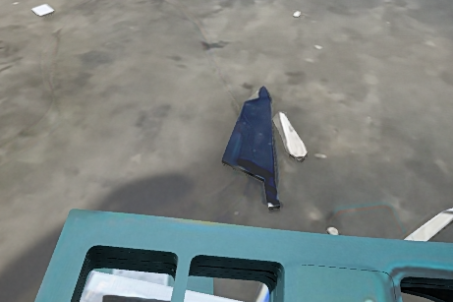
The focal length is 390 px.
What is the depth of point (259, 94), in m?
0.35
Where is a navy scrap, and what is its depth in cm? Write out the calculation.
Position in the image: (255, 148)
Opposite edges: (225, 150), (273, 146)
Size in pixels = √((273 − 225)² + (150 − 146)²) = 48 px
Physical size ≈ 3.8 cm
Distance from the camera = focal length × physical size ÷ size in pixels = 390 × 3.8 ÷ 48 = 30.9 cm
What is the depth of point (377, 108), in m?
0.35
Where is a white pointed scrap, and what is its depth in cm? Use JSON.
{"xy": [300, 149], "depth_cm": 31.2}
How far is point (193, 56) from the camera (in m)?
0.40
